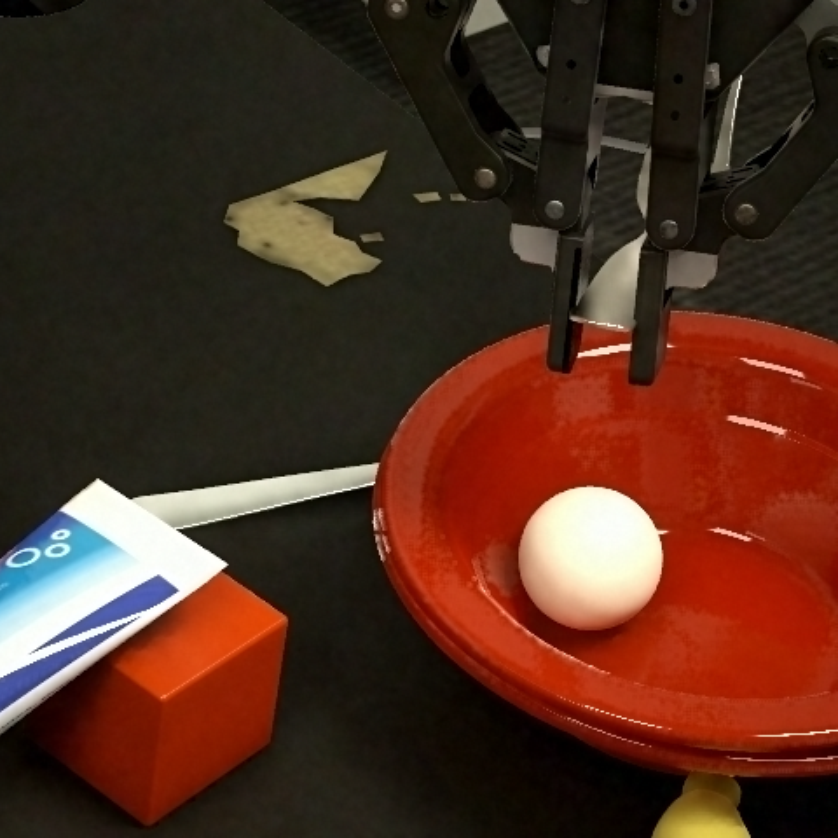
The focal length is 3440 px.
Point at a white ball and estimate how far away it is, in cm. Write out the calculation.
Location: (597, 575)
Opposite edges: (518, 558), (661, 558)
Apparent size = 661 - 518 = 143 px
True size ≈ 3.9 cm
Distance = focal length · true size / apparent size = 3440 · 3.9 / 143 = 93.8 cm
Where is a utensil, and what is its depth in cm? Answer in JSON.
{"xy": [233, 496], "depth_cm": 99.2}
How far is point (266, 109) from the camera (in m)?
1.156
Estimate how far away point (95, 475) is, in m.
1.001
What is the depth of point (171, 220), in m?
1.102
